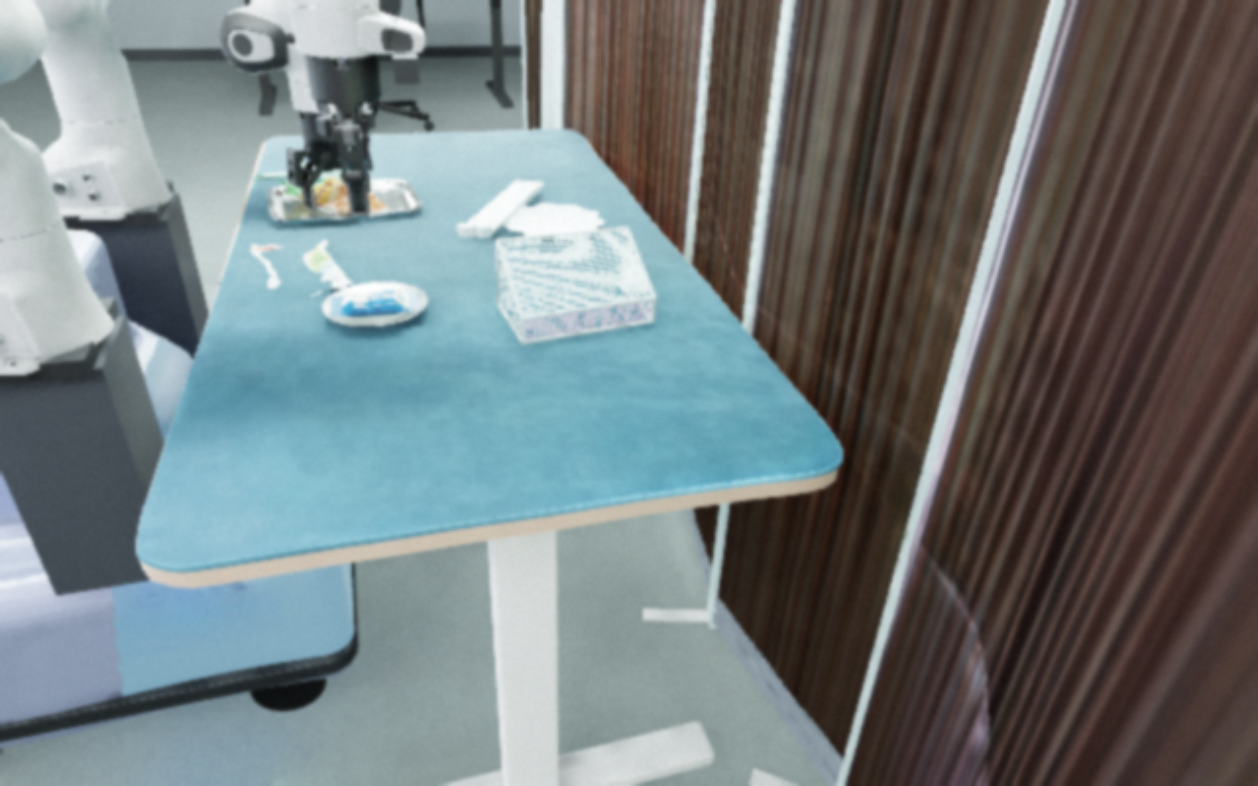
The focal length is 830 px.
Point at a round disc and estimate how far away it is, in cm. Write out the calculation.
Pixel: (400, 285)
Opposite edges: (322, 303), (426, 303)
Size in pixels = 426 - 322 = 104 px
True size ≈ 13.6 cm
Distance = focal length * true size / size in pixels = 830 * 13.6 / 104 = 108.5 cm
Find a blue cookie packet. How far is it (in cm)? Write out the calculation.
Pixel: (370, 303)
Opposite edges: (330, 303), (418, 303)
Size in pixels = 418 - 330 = 88 px
True size ≈ 11.5 cm
Distance = focal length * true size / size in pixels = 830 * 11.5 / 88 = 108.5 cm
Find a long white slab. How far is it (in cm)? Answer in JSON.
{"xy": [488, 223], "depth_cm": 137.6}
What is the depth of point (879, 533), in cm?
110.9
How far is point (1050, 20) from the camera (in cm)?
71.5
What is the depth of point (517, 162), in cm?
172.3
